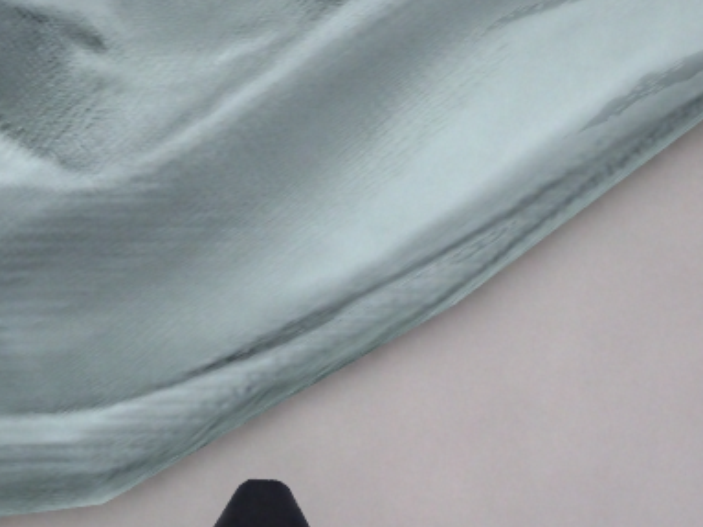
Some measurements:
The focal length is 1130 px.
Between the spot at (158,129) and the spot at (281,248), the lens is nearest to the spot at (158,129).
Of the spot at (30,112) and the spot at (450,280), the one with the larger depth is the spot at (450,280).
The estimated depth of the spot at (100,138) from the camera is 21 cm.
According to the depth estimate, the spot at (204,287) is 25 cm from the camera.
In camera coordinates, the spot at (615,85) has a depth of 26 cm.
